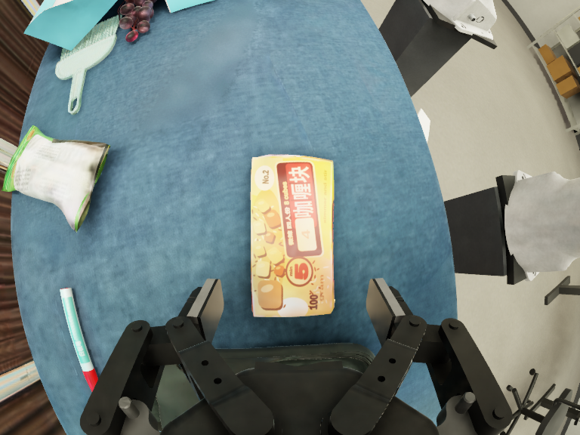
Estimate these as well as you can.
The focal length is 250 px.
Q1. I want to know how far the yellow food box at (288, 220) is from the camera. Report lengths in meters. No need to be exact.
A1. From the viewpoint of this photo, the yellow food box at (288, 220) is 0.23 m away.

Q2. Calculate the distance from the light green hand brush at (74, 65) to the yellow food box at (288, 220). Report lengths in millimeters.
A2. The segment joining the light green hand brush at (74, 65) and the yellow food box at (288, 220) has a length of 392 mm.

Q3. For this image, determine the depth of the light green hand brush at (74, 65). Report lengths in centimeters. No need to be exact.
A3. In camera coordinates, the light green hand brush at (74, 65) has a depth of 23 cm.

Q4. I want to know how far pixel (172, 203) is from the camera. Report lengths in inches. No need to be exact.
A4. Pixel (172, 203) lies at roughly 9 in from the camera.

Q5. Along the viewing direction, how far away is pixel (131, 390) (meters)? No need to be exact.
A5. Pixel (131, 390) appears at a camera distance of 0.06 m.

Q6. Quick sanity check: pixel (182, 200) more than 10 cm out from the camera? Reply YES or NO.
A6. YES.

